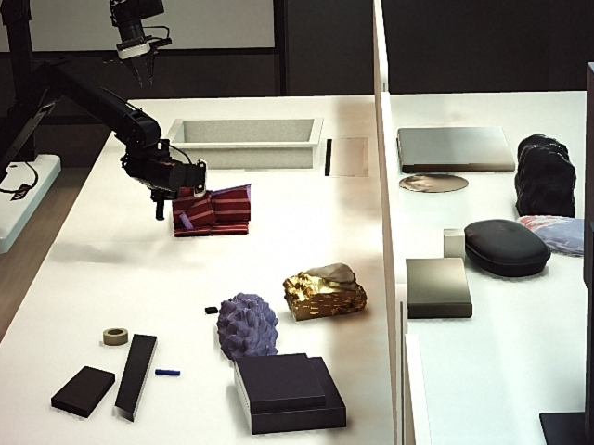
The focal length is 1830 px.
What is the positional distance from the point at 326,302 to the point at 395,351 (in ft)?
2.691

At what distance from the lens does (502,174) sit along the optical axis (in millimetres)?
4244

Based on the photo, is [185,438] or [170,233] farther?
[170,233]

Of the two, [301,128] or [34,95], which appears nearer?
[34,95]

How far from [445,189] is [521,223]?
15.10 inches

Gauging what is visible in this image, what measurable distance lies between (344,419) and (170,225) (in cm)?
119.0

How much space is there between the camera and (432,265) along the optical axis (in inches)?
137.38

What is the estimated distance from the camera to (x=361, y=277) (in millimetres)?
3528

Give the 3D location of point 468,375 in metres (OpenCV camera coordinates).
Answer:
(0.282, 0.253, 3.008)

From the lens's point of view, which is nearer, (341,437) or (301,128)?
(341,437)

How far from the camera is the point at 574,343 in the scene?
123.75 inches

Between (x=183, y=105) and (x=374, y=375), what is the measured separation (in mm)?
2154

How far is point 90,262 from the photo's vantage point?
366.5 centimetres

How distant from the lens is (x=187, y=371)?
306.3cm

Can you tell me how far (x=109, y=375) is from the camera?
3012mm

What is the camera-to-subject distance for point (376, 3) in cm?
454.4

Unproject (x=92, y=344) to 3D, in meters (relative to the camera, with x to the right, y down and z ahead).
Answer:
(-0.358, 0.214, 3.203)
